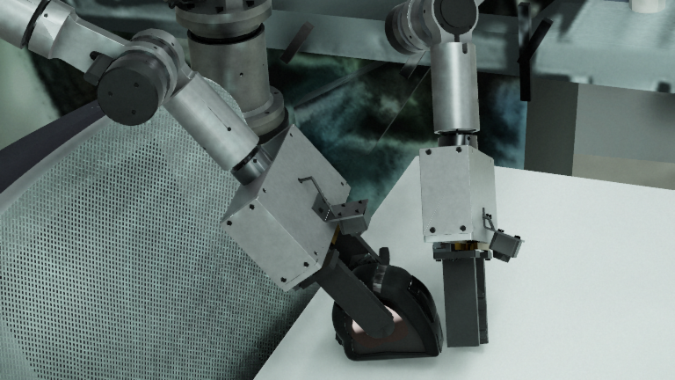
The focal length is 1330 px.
Input: Estimate the real-world distance between the spot at (x=460, y=170) and the spot at (x=517, y=375).
Output: 19.8 centimetres
Input: Depth estimate for the spot at (x=281, y=277), please.
Output: 112.5 centimetres
Input: what is distance of the spot at (x=460, y=170) to the camera
Output: 114.7 centimetres
Input: please estimate depth for the spot at (x=573, y=273)
Output: 133.7 centimetres
Input: Let me know whether the spot at (x=422, y=346) is farther from the camera than 50 centimetres.
Output: yep
Input: I want to know how far the spot at (x=112, y=162) is from the camera.
Output: 117.5 centimetres
Input: From the camera's point of view, is the spot at (x=517, y=375) more than 200 centimetres away?
Output: nope
Input: depth from camera for the spot at (x=39, y=141)
Output: 117.9 centimetres
